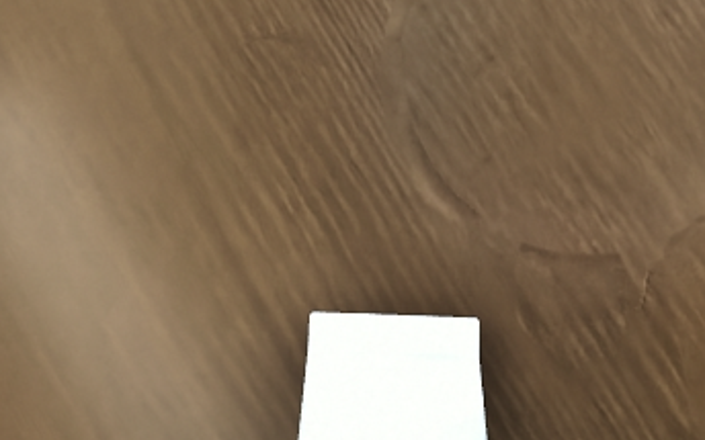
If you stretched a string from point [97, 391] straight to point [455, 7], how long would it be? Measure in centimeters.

About 13.4 centimeters.

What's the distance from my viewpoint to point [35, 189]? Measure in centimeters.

Roughly 20.1 centimeters.

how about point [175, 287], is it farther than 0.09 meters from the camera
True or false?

true

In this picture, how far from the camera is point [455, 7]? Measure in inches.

Around 8.1 inches.

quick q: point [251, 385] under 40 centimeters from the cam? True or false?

true

